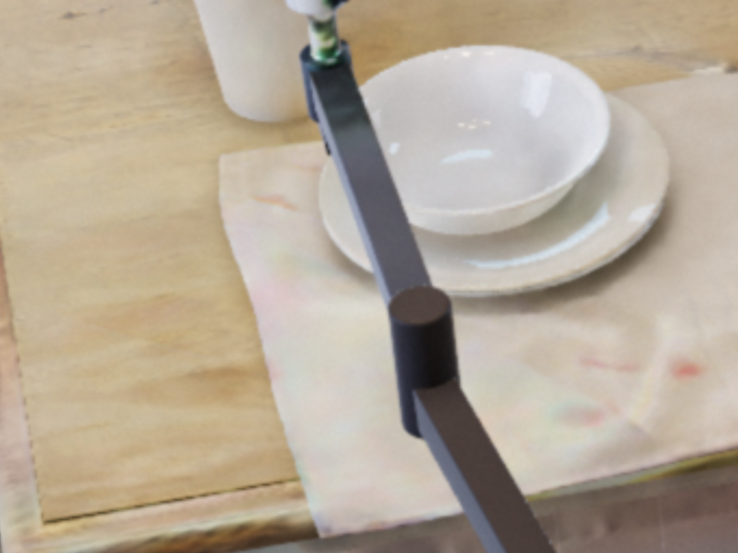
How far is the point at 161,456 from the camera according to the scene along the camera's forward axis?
223.8cm

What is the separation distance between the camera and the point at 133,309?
2.326 meters

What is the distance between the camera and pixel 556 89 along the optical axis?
237.5cm

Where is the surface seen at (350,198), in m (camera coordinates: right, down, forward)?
(-0.007, -0.031, 1.868)

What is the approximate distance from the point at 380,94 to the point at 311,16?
45.7 cm

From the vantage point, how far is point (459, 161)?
2.374m

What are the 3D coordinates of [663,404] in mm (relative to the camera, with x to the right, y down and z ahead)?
(137, 60, 2227)

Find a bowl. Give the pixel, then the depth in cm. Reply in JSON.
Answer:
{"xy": [541, 116], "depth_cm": 238.1}

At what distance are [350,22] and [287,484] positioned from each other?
14.34 inches

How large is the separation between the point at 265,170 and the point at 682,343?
0.256 m

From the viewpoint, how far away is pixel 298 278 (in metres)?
2.326

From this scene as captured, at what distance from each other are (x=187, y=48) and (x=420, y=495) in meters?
0.383

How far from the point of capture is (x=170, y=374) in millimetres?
2284

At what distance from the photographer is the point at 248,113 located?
243.2 centimetres

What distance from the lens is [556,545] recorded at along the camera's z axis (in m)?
2.287
